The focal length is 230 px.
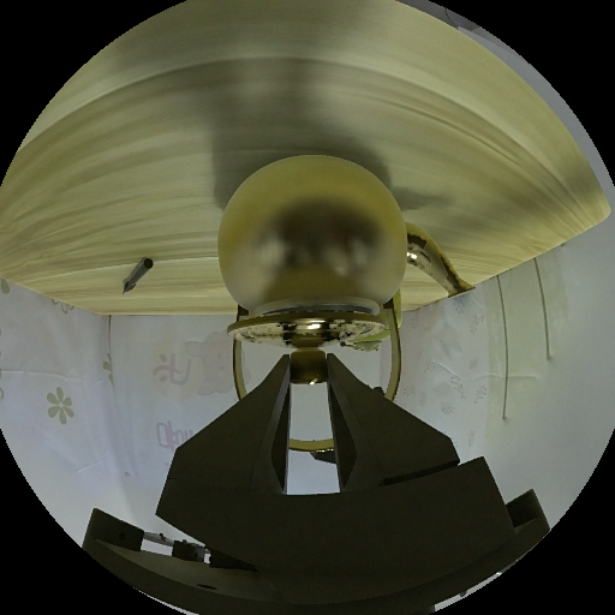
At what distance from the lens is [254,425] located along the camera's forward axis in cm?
5.0

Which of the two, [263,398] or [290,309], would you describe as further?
[290,309]

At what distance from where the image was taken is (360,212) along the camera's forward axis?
0.310 feet

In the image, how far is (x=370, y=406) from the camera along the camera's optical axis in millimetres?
58

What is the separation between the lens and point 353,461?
0.077 metres

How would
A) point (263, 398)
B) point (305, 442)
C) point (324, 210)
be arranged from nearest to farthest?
point (263, 398)
point (324, 210)
point (305, 442)

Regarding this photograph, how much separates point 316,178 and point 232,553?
0.126 meters

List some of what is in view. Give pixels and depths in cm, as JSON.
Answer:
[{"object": "brass teapot lid", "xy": [316, 322], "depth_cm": 7.6}]

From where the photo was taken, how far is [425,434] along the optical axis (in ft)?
0.137

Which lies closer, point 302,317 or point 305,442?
point 302,317

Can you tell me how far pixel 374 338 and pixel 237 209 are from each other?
29.0 cm

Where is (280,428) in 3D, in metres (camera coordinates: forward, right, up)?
(0.088, -0.012, -0.052)

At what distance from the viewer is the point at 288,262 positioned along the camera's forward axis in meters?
0.096

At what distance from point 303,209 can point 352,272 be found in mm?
35

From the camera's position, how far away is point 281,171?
0.321ft

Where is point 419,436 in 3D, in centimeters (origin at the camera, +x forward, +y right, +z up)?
(4.1, 2.5, -2.9)

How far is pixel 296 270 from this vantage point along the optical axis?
0.097m

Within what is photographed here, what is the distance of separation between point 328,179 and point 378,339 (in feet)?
0.969
